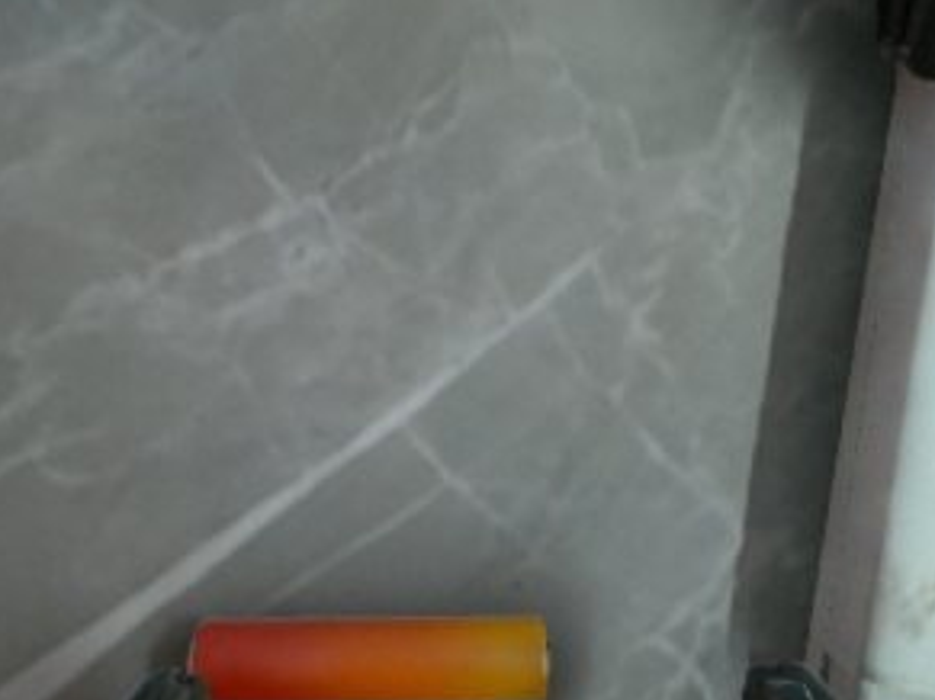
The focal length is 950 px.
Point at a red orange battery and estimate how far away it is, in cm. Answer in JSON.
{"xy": [473, 656], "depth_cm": 11.2}
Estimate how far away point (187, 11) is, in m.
0.118
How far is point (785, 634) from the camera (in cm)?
12.3
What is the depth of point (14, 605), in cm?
11.9
